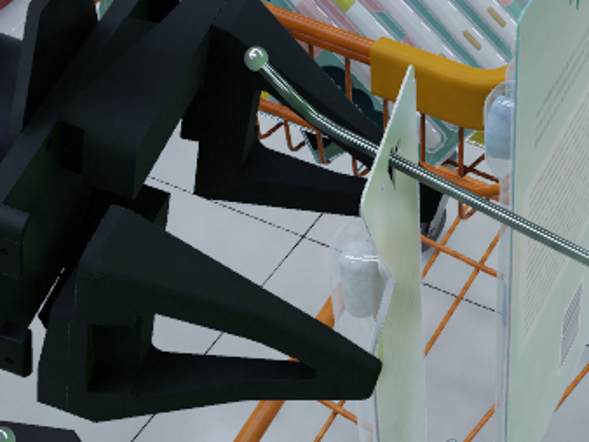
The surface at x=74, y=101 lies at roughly 0.315 metres from the camera.
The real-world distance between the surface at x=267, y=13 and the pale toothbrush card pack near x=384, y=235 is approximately 0.080 metres.
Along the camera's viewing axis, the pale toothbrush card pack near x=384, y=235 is 0.311 metres out.
